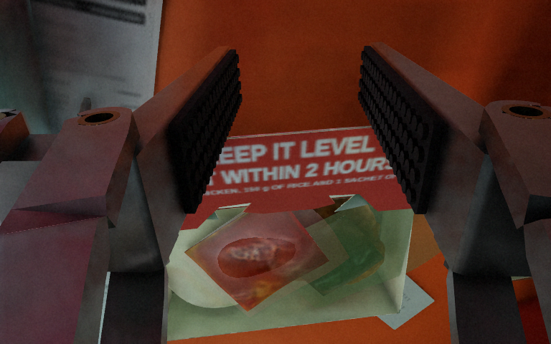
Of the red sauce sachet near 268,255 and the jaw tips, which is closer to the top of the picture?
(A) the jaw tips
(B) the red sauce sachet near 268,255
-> (A)
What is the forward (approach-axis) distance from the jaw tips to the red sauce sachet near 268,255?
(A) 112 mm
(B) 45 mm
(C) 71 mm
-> (B)
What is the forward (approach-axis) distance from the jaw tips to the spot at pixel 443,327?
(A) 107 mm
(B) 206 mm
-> (A)
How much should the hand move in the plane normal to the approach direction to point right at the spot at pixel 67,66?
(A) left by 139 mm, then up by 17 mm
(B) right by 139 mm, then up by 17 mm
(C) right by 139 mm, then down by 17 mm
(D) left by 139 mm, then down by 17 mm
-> (D)
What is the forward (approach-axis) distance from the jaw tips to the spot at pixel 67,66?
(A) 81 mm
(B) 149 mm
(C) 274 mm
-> (A)
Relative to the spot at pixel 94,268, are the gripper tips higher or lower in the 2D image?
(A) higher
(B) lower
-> (A)
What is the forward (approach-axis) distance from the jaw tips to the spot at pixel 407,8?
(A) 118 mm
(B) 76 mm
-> (A)
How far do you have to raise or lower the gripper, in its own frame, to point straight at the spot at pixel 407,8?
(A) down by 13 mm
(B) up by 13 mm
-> (B)
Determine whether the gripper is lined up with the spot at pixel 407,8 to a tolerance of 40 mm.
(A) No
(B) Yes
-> (A)
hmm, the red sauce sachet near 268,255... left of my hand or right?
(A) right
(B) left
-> (B)
